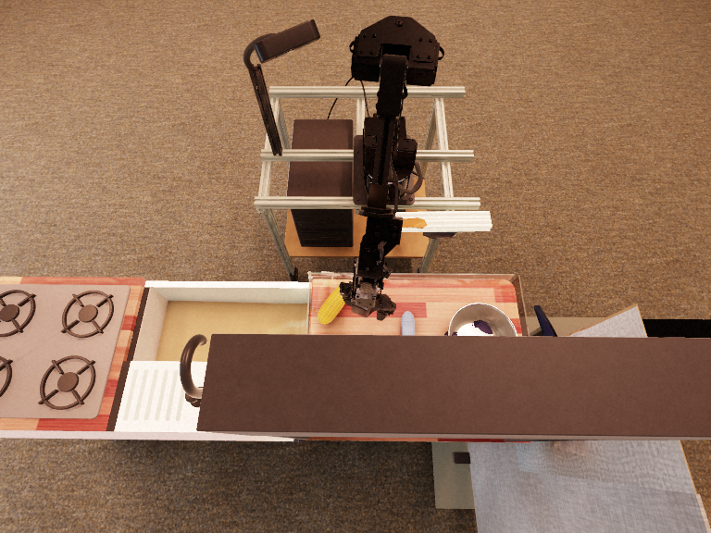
When the point at x=114, y=367 and the point at x=629, y=422 are compared by distance to the camera, the closer is the point at x=629, y=422.
The distance from the camera to the point at x=282, y=247 is 43.1 inches.
In the comparison between the point at x=357, y=502 and the point at x=278, y=303, the closer to the camera is the point at x=278, y=303.
